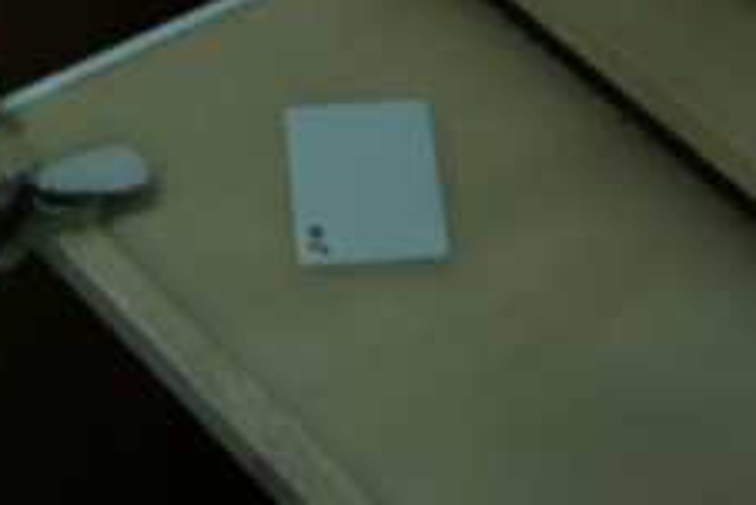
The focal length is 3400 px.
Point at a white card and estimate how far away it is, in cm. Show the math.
Location: (342, 158)
Opposite edges: (291, 190), (437, 176)
Apparent size = sqrt((437 - 291)^2 + (190 - 176)^2) = 147 px
Actual size ≈ 5.4 cm
Distance = focal length * actual size / apparent size = 3400 * 5.4 / 147 = 124.9 cm
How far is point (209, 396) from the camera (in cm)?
116.7
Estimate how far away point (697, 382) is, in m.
1.168
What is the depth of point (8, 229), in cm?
122.1
